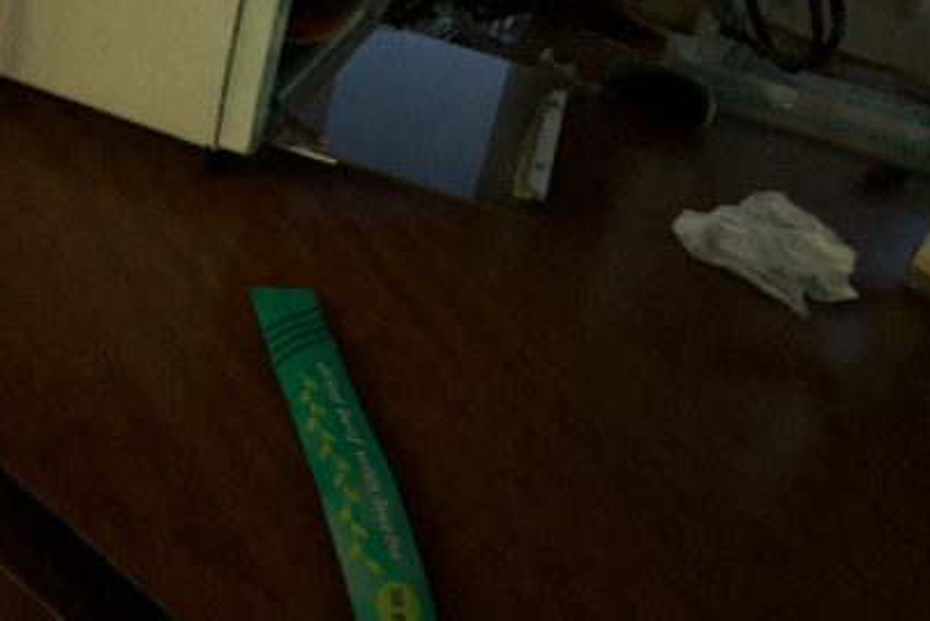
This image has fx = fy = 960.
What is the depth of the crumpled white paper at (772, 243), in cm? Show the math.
Actual size: about 10.8 cm
Endpoints: (713, 210), (855, 291)
Apparent size = sqrt((855 - 713)^2 + (291 - 210)^2) = 163 px
Depth = focal length * actual size / apparent size = 960 * 10.8 / 163 = 63.6 cm
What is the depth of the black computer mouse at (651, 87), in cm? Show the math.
Actual size: about 10.1 cm
Endpoints: (607, 68), (712, 114)
Apparent size = sqrt((712 - 607)^2 + (114 - 68)^2) = 115 px
Depth = focal length * actual size / apparent size = 960 * 10.1 / 115 = 84.3 cm
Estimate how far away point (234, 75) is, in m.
0.526
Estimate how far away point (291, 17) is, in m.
0.568
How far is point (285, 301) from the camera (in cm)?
47.5
